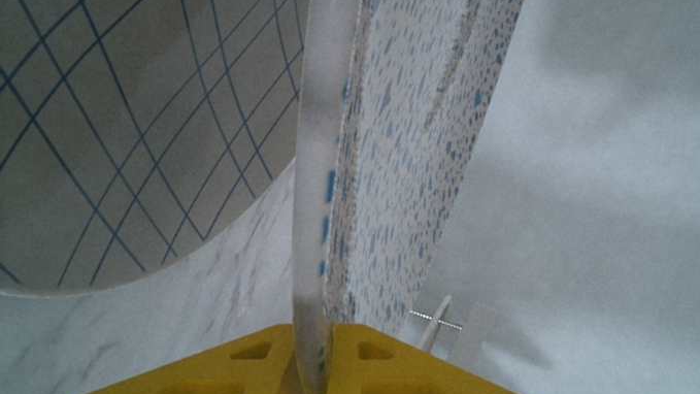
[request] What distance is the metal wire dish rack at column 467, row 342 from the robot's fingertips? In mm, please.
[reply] 323 millimetres, roughly.
